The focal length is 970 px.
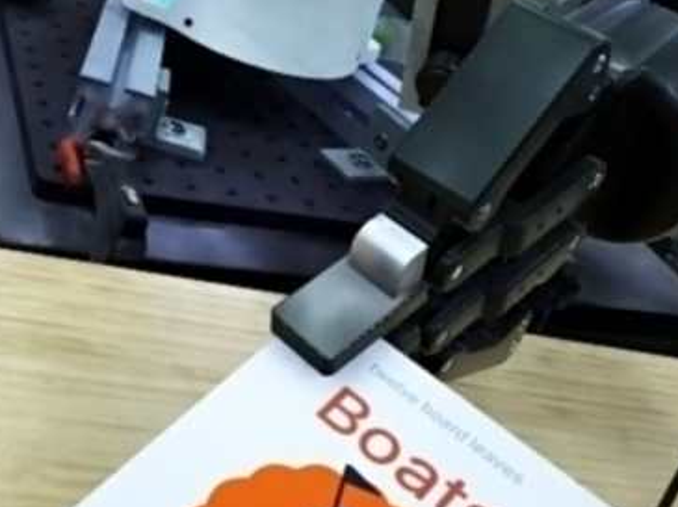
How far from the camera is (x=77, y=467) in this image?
0.289m

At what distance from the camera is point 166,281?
38.7 cm

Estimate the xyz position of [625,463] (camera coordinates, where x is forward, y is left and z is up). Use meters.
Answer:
(0.399, -0.109, -0.080)

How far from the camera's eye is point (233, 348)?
1.203 ft

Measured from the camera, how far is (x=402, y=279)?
0.804 ft

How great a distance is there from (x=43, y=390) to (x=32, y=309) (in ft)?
0.139

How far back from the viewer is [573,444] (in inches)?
15.60

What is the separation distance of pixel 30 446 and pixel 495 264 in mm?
148

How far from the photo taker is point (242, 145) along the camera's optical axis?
60.5cm

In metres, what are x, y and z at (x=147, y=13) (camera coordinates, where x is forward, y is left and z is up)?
(0.585, 0.119, 0.149)

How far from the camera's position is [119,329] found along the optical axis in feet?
1.150

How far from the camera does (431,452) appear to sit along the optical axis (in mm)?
229

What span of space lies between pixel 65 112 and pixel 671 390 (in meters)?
0.351

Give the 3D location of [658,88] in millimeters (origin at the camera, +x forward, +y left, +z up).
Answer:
(286, -90, 48)

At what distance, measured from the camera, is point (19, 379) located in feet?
1.016

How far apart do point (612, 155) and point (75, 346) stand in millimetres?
187
